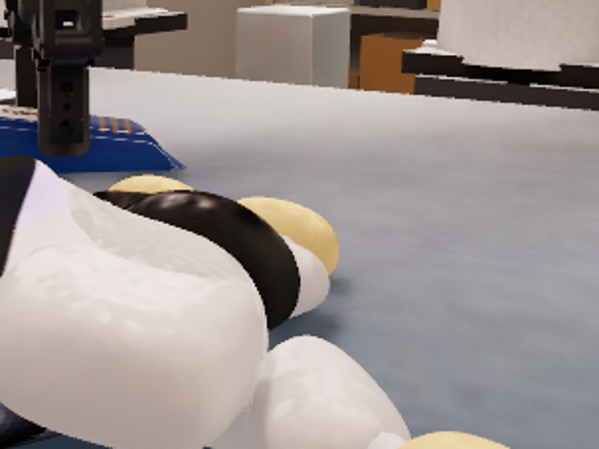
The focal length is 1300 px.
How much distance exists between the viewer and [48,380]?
0.242m

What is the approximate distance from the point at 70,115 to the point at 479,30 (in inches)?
19.08

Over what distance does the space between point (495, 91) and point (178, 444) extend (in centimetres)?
74.1

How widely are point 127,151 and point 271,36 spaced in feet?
1.990

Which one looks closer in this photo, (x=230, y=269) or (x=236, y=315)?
(x=236, y=315)

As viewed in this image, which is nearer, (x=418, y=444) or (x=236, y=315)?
(x=418, y=444)

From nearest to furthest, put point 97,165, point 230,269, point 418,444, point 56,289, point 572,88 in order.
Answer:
point 418,444
point 56,289
point 230,269
point 97,165
point 572,88

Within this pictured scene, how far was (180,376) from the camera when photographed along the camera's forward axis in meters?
0.238

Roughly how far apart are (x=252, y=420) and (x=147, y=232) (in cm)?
6.4

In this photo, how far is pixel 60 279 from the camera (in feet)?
0.819

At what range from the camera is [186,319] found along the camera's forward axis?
245 mm

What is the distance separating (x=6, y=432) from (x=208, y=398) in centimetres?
5.1

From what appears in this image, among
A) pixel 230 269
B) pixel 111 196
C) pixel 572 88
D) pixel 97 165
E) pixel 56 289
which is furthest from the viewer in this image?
pixel 572 88

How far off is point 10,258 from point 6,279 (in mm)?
11

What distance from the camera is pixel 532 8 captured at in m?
0.938

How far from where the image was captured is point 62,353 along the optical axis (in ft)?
0.788

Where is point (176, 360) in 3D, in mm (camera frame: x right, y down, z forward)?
(-22, 25, 238)

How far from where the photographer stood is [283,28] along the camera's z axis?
115.9cm

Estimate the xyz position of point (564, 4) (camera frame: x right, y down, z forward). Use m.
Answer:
(0.189, -0.157, 0.936)

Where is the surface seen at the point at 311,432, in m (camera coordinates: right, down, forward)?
(0.002, 0.038, 0.243)

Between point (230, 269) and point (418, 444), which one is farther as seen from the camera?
point (230, 269)

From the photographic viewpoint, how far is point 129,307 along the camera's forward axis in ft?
0.804

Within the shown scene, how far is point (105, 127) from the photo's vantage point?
57.8cm
